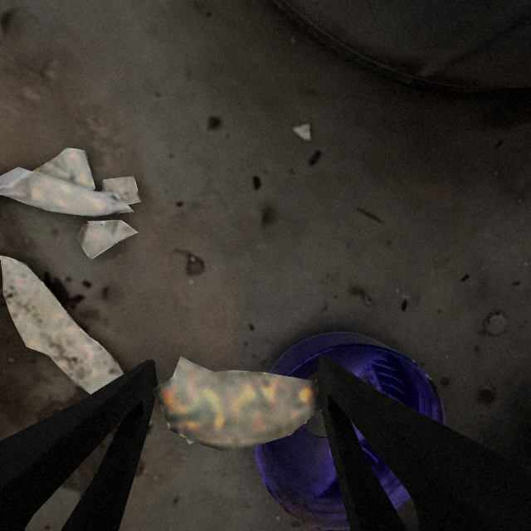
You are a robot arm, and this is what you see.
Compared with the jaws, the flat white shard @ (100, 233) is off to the left.
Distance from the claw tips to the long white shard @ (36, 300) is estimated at 0.129 m.
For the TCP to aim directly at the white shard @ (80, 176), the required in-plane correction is 0.089 m to the left and 0.072 m up.
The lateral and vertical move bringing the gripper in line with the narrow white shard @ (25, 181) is 0.116 m to the left and 0.069 m up.
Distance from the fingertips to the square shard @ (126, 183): 0.121 m.
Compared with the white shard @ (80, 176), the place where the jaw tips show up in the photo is lower.
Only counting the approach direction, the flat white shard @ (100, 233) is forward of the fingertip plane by 0.070 m.
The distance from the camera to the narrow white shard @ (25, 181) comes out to 0.148 m.
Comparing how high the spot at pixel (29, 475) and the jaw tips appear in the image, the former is lower.
